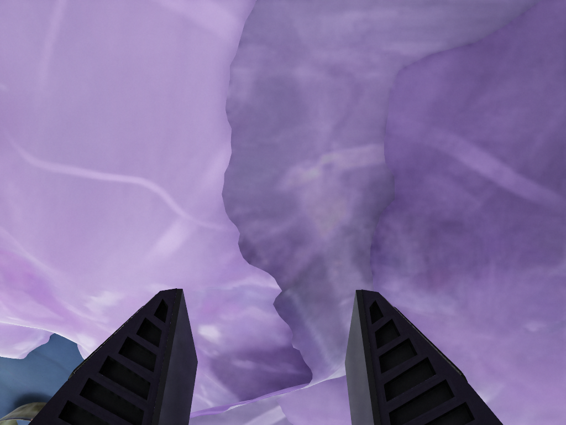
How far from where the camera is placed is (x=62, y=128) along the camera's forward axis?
0.12 meters

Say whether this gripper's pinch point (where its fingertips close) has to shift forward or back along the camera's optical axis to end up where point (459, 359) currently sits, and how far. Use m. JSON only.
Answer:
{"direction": "forward", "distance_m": 0.035}

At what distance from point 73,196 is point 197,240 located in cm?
3.2

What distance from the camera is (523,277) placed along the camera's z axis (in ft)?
0.42

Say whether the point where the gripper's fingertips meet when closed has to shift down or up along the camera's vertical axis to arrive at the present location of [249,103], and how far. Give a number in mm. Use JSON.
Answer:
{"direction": "up", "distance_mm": 43}

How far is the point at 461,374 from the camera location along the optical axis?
0.306 feet

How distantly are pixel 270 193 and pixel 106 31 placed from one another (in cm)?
4.7

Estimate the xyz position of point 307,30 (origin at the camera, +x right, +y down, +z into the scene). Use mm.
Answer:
(4, -29, 87)

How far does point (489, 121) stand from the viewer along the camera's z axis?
0.11m

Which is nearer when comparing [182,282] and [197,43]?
[197,43]

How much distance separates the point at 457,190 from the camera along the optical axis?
118 millimetres

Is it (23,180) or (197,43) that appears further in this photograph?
(23,180)

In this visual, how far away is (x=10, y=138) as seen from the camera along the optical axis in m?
0.13

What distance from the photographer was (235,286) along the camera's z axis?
0.488 feet

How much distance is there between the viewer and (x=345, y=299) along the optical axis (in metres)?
0.13

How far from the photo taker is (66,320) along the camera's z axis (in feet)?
0.59

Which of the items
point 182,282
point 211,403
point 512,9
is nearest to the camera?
point 512,9

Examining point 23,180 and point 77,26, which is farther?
point 23,180

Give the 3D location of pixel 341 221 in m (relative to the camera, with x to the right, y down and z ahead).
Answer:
(0.013, 0.002, 0.119)

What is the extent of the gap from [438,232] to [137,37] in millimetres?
77

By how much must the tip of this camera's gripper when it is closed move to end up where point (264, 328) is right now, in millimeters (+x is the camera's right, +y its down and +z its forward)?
(-3, 9, 40)

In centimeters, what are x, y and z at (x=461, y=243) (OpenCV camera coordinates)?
(4.2, 0.7, 12.6)

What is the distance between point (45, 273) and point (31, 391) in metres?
0.12

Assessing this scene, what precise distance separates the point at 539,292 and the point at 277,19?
9.3cm

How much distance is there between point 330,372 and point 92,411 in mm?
70

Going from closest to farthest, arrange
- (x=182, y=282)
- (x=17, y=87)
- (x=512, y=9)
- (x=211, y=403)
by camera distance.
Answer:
(x=512, y=9) < (x=17, y=87) < (x=182, y=282) < (x=211, y=403)

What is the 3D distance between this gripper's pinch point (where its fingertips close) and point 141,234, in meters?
0.05
